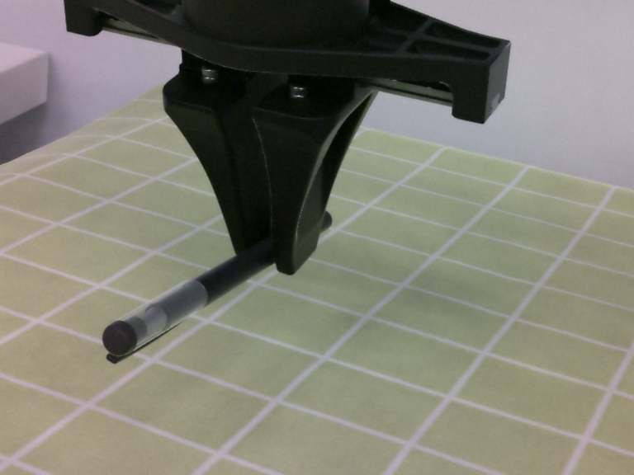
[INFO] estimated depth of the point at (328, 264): 52.7 cm
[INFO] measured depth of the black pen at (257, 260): 41.1 cm
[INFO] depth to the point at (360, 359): 44.8 cm
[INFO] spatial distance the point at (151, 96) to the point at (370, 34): 37.8 cm
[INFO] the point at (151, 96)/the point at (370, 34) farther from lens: the point at (151, 96)
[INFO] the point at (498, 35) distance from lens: 68.1 cm
